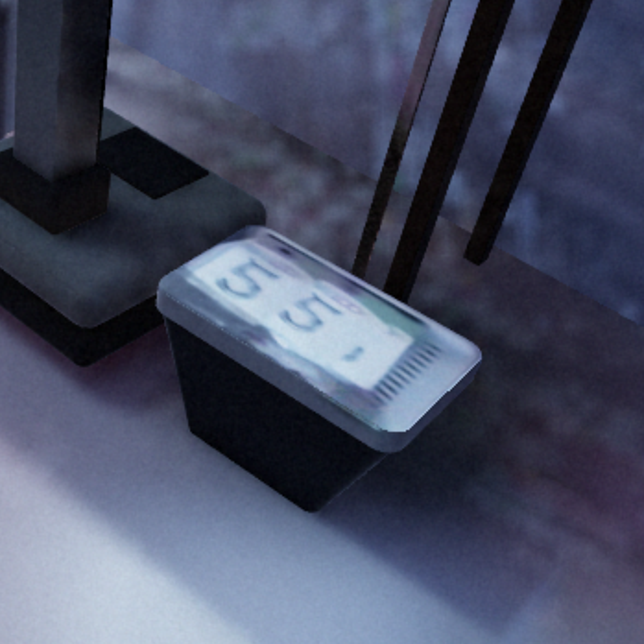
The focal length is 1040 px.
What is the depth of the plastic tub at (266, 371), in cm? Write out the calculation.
Real size ≈ 44.2 cm
Edges: (168, 274), (409, 441)
Size in the image = √((409 - 168)² + (441 - 274)²) = 293 px
Distance from the camera = focal length × real size / size in the image = 1040 × 44.2 / 293 = 156.9 cm
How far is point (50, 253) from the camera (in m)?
1.707
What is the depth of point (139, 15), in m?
2.659
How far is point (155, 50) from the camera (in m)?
2.673
